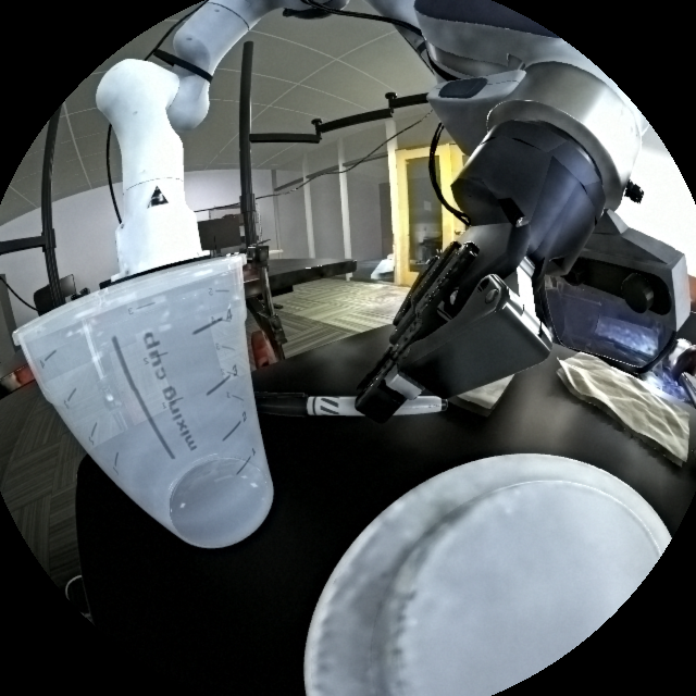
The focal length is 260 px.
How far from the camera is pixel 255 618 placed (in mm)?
56

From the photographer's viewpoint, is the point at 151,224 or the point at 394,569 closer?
the point at 394,569

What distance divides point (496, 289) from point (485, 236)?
0.172ft

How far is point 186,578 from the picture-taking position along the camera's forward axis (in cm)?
6.7

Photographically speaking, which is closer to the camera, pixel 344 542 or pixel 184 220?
pixel 344 542

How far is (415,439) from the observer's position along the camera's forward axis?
151 millimetres

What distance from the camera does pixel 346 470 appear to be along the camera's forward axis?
13.3 centimetres

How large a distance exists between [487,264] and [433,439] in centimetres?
10.9

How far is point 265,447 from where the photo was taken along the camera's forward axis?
15.1cm

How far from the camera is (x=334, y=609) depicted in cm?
6.1

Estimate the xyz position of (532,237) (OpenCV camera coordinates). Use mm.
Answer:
(69, -41, 74)

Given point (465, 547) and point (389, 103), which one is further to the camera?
point (389, 103)

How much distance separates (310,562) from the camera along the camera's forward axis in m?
0.083

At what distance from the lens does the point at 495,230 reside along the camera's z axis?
0.307 ft

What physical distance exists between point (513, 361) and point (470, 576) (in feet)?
0.262

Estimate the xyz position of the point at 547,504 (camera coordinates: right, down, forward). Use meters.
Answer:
(0.091, 0.071, 0.078)

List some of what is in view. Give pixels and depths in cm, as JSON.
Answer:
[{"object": "marker", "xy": [345, 404], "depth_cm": 15.3}, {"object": "clear plastic cup", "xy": [166, 358], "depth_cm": 4.9}, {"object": "beige rectangular sheet", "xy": [616, 389], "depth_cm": 14.7}]

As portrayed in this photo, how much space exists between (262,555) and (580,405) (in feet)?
0.802
